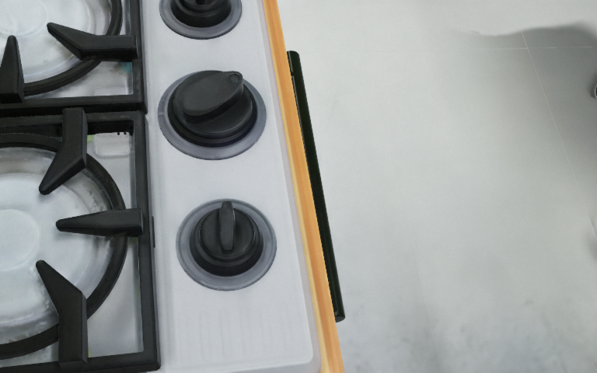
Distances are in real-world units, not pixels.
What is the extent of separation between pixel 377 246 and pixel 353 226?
0.155 ft

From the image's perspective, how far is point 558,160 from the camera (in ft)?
3.692

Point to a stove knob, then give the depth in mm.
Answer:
(195,112), 357 mm

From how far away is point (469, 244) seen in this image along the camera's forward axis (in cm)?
103.0

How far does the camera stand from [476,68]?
120.3 centimetres

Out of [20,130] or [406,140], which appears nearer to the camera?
[20,130]

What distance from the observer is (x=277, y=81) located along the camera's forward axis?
417 mm

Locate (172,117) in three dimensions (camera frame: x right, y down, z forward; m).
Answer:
(-0.068, -0.037, 0.368)

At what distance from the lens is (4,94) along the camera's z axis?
349 mm

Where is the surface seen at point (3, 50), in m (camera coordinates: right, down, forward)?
(-0.164, -0.076, 0.377)

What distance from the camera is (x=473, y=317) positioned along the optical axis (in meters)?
0.973

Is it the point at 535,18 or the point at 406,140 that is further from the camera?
the point at 535,18

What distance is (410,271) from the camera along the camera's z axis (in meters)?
0.996

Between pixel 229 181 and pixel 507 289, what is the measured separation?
0.743 meters

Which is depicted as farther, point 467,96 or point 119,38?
point 467,96

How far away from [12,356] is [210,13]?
219 millimetres

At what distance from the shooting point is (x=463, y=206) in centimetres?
106.1

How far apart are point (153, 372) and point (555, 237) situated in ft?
2.879
